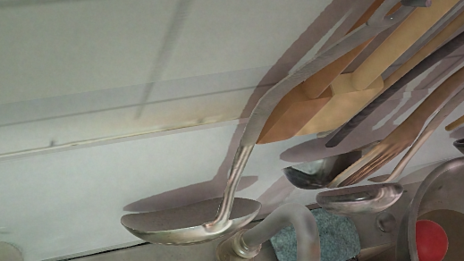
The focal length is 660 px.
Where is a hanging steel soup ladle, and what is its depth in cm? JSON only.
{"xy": [346, 201], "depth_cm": 66.7}
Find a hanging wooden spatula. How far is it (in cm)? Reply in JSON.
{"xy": [434, 98], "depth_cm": 51.7}
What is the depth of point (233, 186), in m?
0.620
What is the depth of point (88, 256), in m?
0.926
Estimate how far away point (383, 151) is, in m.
0.586
